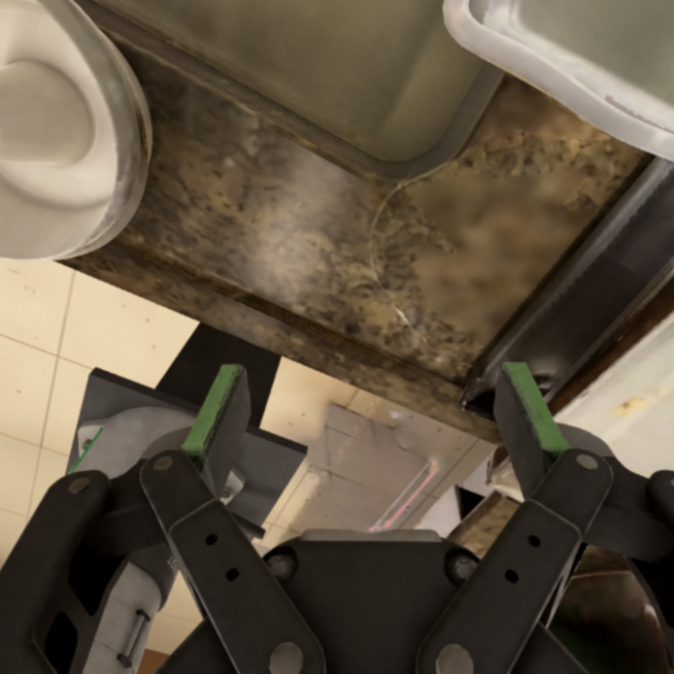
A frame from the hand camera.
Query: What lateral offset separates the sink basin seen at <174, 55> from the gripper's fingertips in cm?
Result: left: 16.0
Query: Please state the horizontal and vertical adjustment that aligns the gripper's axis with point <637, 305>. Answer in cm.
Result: right: 18.2, down: 4.0
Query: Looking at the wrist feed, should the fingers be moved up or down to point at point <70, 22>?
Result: up
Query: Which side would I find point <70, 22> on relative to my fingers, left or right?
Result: left
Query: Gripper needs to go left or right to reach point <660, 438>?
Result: right
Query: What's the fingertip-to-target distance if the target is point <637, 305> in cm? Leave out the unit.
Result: 22.5
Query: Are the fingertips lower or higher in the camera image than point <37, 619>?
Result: higher
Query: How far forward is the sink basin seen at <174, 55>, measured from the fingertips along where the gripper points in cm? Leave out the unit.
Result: 26.1
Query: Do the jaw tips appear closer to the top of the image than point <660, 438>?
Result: yes
